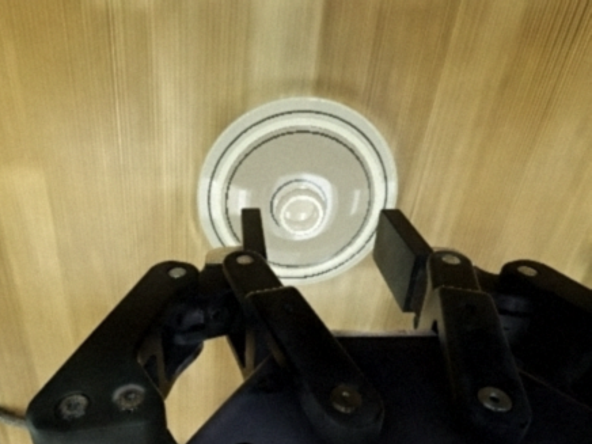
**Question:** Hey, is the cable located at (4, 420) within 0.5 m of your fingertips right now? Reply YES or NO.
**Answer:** YES.

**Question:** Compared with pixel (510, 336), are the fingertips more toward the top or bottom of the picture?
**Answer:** Top.

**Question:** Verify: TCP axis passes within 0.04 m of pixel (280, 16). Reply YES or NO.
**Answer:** NO.

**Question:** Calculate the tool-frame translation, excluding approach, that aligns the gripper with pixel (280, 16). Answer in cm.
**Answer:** 1.3 cm left, 7.1 cm up.

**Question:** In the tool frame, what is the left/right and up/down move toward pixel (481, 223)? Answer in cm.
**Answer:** 9.2 cm right, 2.0 cm down.

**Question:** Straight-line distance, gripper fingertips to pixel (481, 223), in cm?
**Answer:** Approx. 10.4 cm.

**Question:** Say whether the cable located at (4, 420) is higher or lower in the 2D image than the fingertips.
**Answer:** Lower.

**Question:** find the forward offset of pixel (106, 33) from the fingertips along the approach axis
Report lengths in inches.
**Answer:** Approx. 1.8 in.

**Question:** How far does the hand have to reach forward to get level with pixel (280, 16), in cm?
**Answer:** Approx. 4.6 cm.

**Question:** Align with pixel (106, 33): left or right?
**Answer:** Left.

